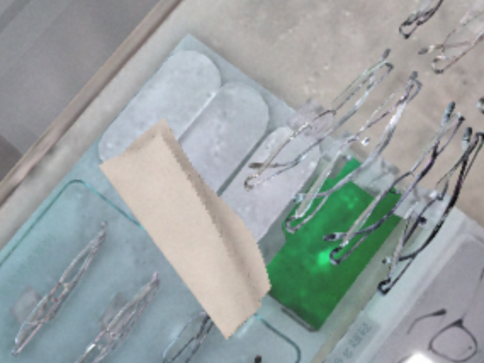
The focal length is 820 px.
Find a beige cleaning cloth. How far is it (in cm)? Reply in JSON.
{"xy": [145, 189], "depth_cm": 56.1}
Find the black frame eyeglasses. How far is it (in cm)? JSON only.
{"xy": [423, 207], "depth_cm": 57.3}
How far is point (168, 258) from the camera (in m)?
0.558
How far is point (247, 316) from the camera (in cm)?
54.9
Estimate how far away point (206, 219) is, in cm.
55.7
